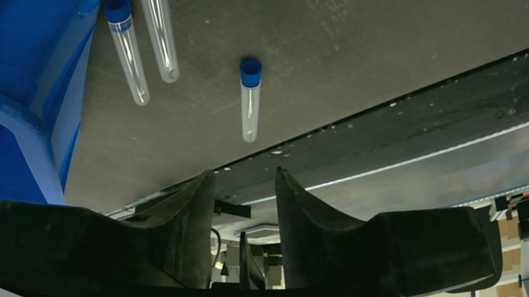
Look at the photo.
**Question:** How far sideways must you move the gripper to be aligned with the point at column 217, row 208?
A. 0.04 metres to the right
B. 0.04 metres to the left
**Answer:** B

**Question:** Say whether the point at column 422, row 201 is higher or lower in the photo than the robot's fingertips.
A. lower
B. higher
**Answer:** A

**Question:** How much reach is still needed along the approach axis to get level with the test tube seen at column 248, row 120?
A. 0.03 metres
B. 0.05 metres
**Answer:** B

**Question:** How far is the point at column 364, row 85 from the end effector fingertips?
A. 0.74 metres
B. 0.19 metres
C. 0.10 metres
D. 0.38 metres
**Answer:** C

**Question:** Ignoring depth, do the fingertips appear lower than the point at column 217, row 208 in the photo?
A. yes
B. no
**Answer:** B

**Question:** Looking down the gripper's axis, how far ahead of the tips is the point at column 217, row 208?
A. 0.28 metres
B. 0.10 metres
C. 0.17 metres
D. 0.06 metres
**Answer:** B

